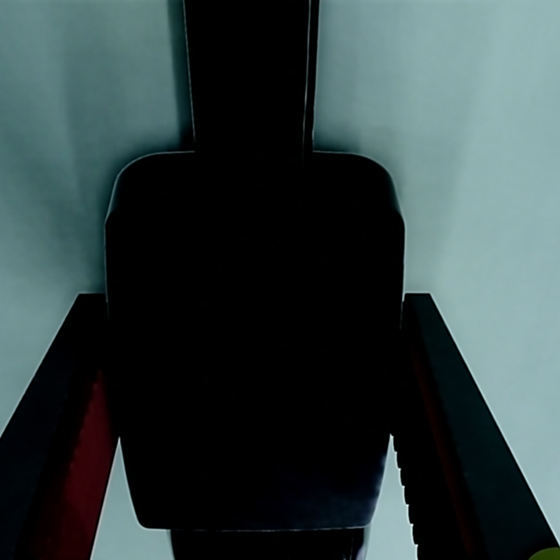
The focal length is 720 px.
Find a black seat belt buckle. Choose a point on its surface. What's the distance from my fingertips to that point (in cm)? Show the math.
Where the fingertips would meet: pixel (254, 343), depth ~ 13.9 cm
Black seat belt buckle: pixel (290, 403), depth ~ 11.9 cm
Ahead = object depth - fingertip depth = 11.9 - 13.9 = -2.0 cm
Right of the fingertips ~ 0.6 cm
Down from the fingertips ~ 0.8 cm
Distance = sqrt(ahead**2 + right**2 + down**2) = sqrt((-2.0)**2 + 0.6**2 + 0.8**2) = 2.2 cm
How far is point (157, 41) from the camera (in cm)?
11.5
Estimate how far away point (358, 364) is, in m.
0.115
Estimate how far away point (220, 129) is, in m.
0.106
